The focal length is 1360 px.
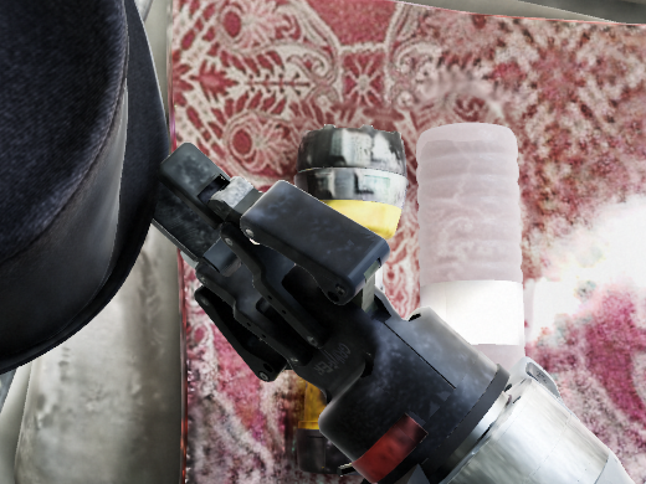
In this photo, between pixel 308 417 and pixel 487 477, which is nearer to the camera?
pixel 487 477

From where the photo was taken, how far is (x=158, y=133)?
0.626 m

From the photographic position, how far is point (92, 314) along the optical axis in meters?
0.586

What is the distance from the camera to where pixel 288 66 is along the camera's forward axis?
2.719 feet

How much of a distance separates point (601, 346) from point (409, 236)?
132 millimetres

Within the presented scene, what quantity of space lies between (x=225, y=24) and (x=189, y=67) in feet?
0.115

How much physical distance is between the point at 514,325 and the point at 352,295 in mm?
263

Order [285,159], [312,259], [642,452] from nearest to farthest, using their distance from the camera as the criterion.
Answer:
[312,259] → [642,452] → [285,159]

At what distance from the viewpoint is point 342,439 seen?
1.937 feet

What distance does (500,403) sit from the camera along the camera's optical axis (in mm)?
591

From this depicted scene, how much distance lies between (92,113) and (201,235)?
119mm

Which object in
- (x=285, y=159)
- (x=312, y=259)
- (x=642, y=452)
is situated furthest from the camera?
(x=285, y=159)

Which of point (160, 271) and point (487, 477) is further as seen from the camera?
point (160, 271)

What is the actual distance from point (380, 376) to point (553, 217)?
0.287 meters

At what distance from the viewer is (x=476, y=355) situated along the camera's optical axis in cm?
59.6

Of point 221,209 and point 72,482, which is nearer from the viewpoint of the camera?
point 221,209

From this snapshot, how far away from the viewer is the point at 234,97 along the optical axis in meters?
0.819

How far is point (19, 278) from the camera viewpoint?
20.73 inches

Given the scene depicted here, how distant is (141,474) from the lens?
80.4 centimetres

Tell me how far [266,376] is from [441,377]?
0.363ft

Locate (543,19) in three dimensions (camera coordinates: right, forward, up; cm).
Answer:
(13.7, 84.8, 13.8)

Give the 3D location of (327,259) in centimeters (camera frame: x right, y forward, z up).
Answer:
(0.2, 55.1, -0.7)

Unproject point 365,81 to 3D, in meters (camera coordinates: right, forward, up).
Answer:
(0.026, 0.843, 0.099)
